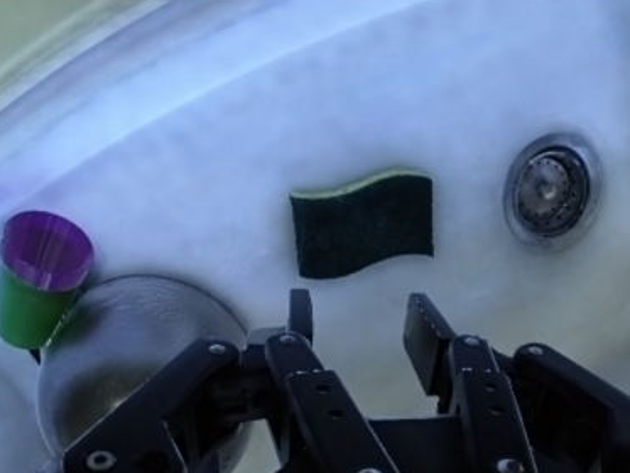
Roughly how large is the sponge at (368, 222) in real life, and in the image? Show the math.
Actual size ≈ 11.1 cm
Edge pixels: (295, 239), (431, 209)
Size in the image = √((431 - 295)² + (239 - 209)²) = 139 px
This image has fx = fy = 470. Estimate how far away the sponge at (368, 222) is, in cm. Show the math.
Depth = focal length · actual size / size in the image = 470 · 11.1 / 139 = 37.5 cm
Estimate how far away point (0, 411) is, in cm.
35.6
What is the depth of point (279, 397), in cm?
12.1
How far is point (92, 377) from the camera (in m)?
0.28
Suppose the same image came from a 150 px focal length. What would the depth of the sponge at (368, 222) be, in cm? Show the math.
Depth = focal length · actual size / size in the image = 150 · 11.1 / 139 = 12.0 cm
